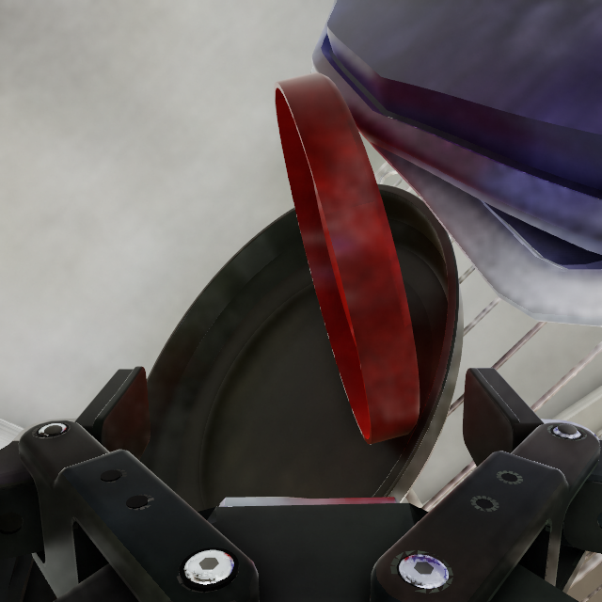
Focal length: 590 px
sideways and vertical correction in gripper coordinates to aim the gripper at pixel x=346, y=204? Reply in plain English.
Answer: It's 0.013 m right and 0.050 m up in the gripper's frame.
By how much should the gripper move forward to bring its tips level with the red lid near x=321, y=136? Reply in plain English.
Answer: Approx. 0.041 m.
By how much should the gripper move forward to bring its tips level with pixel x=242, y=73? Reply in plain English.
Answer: Approx. 0.420 m.
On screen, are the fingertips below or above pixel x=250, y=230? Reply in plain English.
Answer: The fingertips appear below pixel x=250, y=230 in the photo.
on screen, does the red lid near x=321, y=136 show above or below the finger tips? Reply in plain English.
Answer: In the picture, the red lid near x=321, y=136 is above the finger tips.
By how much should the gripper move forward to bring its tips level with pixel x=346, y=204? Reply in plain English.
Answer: Approx. 0.027 m.
